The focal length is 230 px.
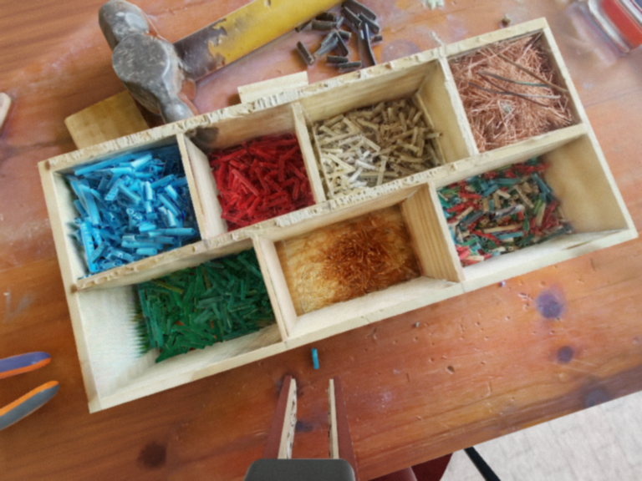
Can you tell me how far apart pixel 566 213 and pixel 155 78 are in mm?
305

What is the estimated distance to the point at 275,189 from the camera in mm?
151

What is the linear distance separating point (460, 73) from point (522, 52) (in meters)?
0.039

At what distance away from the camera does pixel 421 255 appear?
160mm

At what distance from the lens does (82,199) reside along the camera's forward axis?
0.443 ft

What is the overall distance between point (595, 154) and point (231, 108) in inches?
8.41

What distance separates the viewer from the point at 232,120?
0.133m

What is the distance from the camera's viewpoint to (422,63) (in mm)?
135

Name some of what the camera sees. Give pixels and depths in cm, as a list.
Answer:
- wooden compartment box (126,342): 14.2 cm
- hammer (182,60): 17.3 cm
- blue cylinder (92,205): 12.9 cm

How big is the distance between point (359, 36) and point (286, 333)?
25.1cm

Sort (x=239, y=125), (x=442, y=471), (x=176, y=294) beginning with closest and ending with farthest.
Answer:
(x=239, y=125) < (x=176, y=294) < (x=442, y=471)

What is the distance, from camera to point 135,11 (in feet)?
0.566

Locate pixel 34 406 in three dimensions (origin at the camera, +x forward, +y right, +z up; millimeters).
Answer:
(150, -190, -110)

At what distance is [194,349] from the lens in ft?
0.542

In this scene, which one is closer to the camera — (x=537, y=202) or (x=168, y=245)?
(x=168, y=245)

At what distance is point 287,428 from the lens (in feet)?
0.308

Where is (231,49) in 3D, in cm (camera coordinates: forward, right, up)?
(18.0, -7.2, 15.3)

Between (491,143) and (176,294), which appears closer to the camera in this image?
(491,143)
